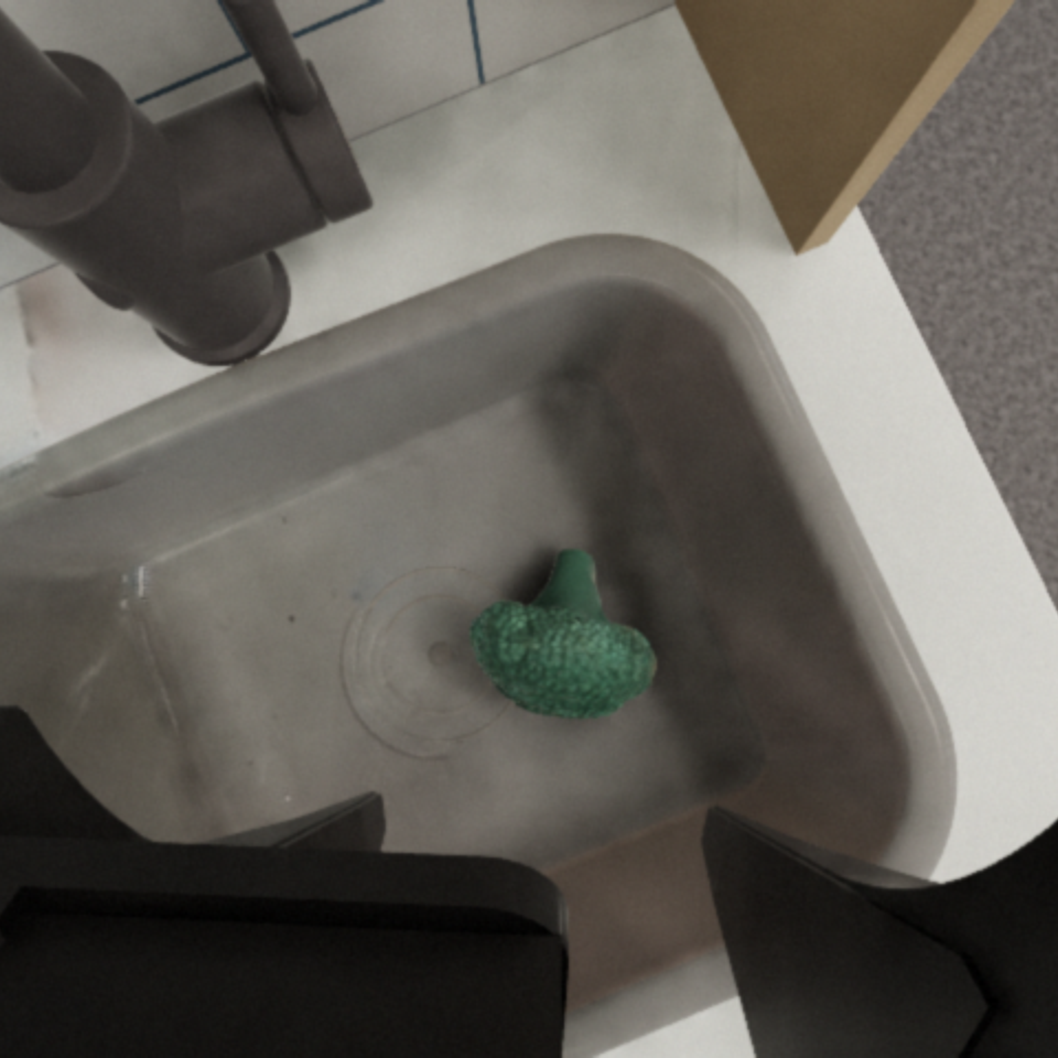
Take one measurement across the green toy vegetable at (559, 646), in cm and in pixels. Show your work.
True span: about 3.9 cm
Edges: (530, 604), (607, 716)
Span in pixels = sqrt((607 - 530)^2 + (716 - 604)^2) = 136 px
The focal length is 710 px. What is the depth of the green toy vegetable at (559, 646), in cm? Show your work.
Distance = focal length * true span / span in pixels = 710 * 3.9 / 136 = 20.4 cm
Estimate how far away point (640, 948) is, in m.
0.170
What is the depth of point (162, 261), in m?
0.138
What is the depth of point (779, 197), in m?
0.175
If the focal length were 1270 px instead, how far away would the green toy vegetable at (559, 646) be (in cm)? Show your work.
Distance = focal length * true span / span in pixels = 1270 * 3.9 / 136 = 36.4 cm
